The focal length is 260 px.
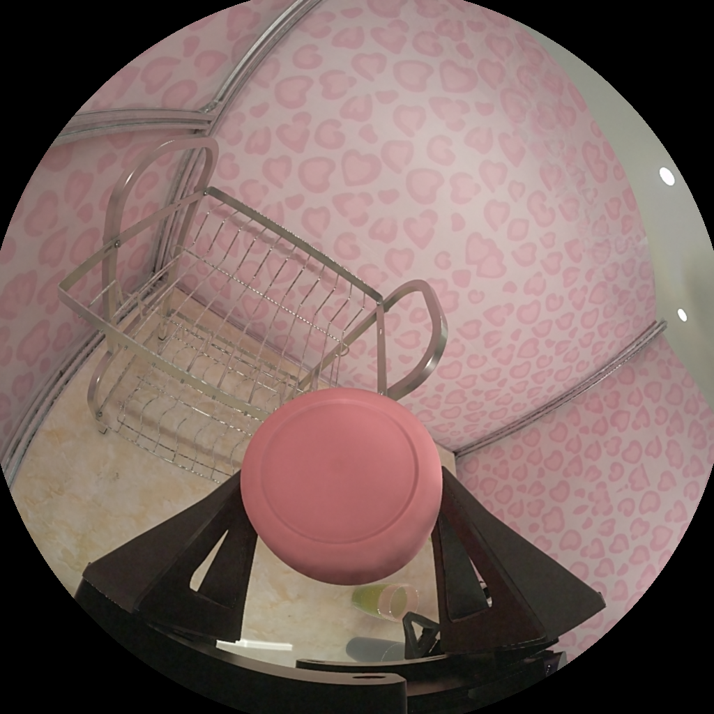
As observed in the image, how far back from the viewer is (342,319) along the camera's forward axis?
59.0 cm

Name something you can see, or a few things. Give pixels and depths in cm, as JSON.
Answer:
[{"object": "silver dish rack", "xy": [144, 157], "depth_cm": 10.2}, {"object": "green cup", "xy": [361, 598], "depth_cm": 34.2}, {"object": "clear pink cup", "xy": [408, 598], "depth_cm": 33.9}]

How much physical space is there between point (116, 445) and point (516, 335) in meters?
0.879

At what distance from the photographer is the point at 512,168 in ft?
1.075

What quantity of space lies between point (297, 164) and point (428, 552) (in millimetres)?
965

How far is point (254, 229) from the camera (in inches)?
17.84

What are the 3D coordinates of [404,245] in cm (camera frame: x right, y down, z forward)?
(9.2, -21.8, 46.5)

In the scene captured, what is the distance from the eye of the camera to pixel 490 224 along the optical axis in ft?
1.352

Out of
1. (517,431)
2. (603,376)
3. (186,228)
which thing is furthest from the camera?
(517,431)

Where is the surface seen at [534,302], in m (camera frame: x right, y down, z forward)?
(0.428, -0.130, 0.507)

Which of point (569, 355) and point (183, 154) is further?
point (569, 355)

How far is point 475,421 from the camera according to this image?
31.93 inches

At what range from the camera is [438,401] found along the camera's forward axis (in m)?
0.756

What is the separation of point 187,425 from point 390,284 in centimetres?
48.9

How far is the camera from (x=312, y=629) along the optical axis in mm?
278

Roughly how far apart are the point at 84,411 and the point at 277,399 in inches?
16.27

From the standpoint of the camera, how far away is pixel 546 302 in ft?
1.643

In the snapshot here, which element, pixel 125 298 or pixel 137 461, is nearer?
pixel 137 461
